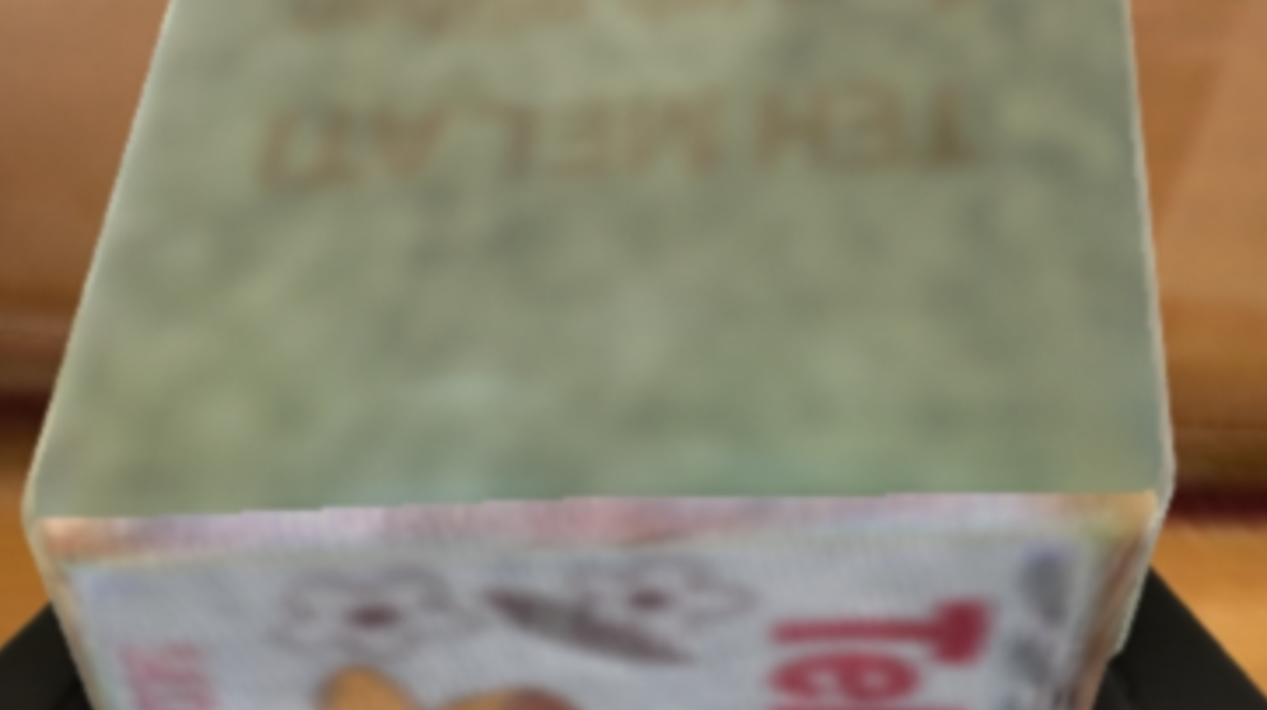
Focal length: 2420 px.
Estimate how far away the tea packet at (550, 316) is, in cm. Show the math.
True span ≈ 5.0 cm
Endpoints: (77, 316), (1158, 316)
Span in the image = 1158 - 77 = 1081 px
Depth = focal length * true span / span in the image = 2420 * 5.0 / 1081 = 11.2 cm
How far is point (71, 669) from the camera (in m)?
0.123
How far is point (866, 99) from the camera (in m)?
0.119
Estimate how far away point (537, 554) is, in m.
0.109
